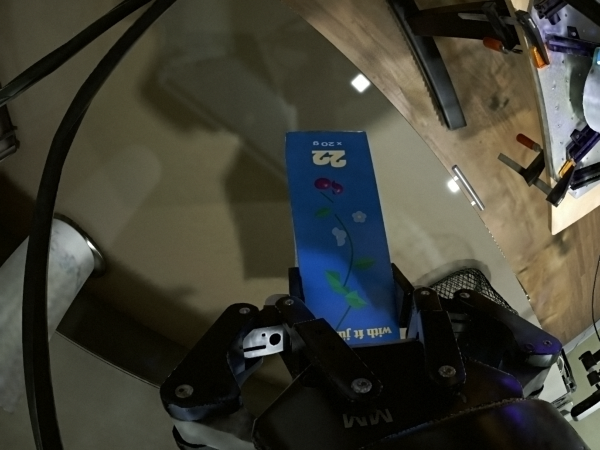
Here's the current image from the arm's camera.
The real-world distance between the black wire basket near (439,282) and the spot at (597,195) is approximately 550 millimetres.
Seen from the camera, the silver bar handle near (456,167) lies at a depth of 462 millimetres.
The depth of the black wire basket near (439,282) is 444 millimetres.
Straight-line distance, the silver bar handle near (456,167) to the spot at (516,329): 443 millimetres.
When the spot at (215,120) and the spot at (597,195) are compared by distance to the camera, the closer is the spot at (215,120).
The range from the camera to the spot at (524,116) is 1114 millimetres.
